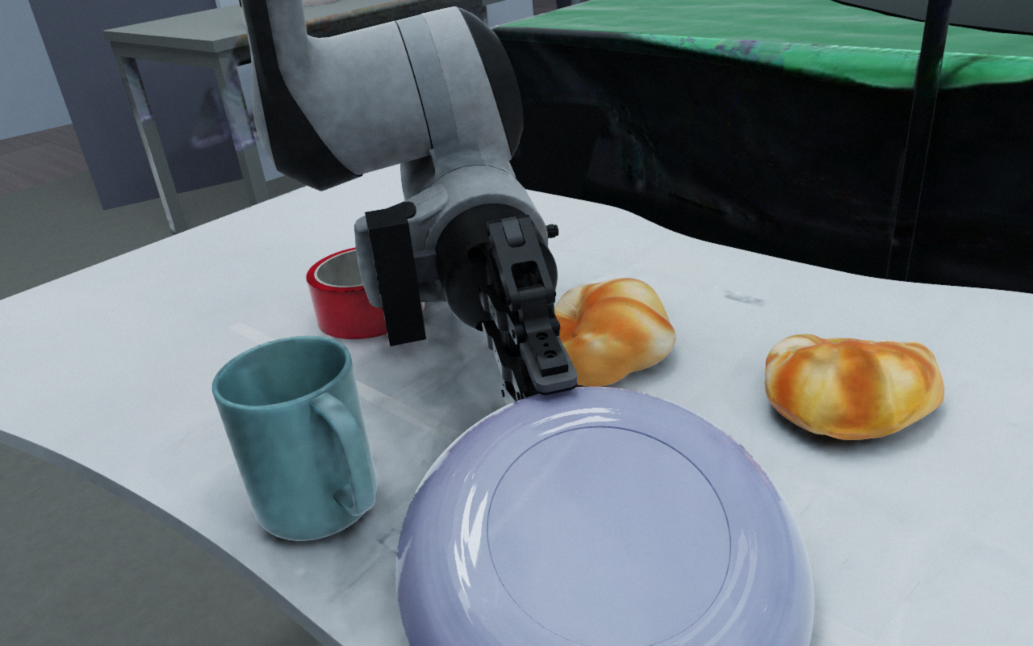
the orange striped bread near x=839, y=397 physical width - 6.4 centimetres
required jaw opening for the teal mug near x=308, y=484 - 7.3 centimetres
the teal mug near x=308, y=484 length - 11.9 centimetres
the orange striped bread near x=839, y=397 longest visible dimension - 10.7 centimetres
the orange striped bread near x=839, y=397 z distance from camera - 49.2 centimetres
